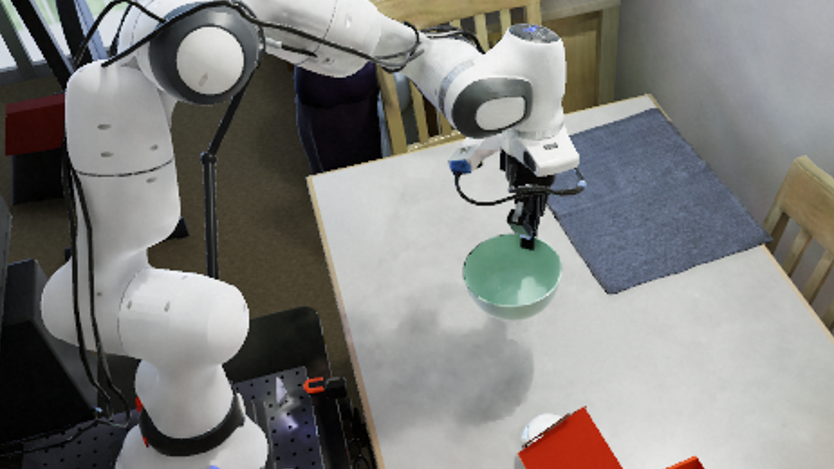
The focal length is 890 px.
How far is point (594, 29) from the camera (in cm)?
228.2
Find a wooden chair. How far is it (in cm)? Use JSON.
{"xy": [807, 206], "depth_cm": 151.9}
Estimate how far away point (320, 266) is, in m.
2.687
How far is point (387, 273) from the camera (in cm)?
160.6
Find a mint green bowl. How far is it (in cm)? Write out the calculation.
Position in the image: (493, 280)
Edges: (462, 267), (559, 286)
Apparent size = sqrt((559 - 462)^2 + (286 - 267)^2) = 99 px
Actual size: about 15.5 cm
Depth = focal length * actual size / apparent size = 890 * 15.5 / 99 = 139.3 cm
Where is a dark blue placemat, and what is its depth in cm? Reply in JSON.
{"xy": [618, 215], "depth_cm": 165.6}
